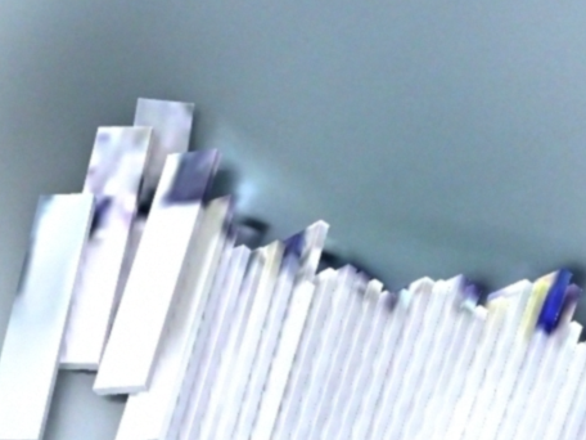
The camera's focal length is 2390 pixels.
camera to the leaflet at [192, 418] distance pls
[millimeters] Just the number.

643

The white insert card at [27, 418] is how far from the camera? [millimeters] Just the number.

649

Give the depth of pixel [270, 224] relative to the camera. [millimeters] Just the number.

698

How far off is pixel [176, 330] from whoever took this picture? [millimeters] Just the number.

659

what depth is pixel [413, 137] at
[millimeters] Just the number.

718

Along the viewing direction, how far away is pixel [328, 63]? [millimeters] Just the number.

733

i need the depth for pixel [368, 284]
[millimeters] Just the number.

671

Less than 270 mm from the camera: is that where pixel [473, 371] is? Return a boolean.

False

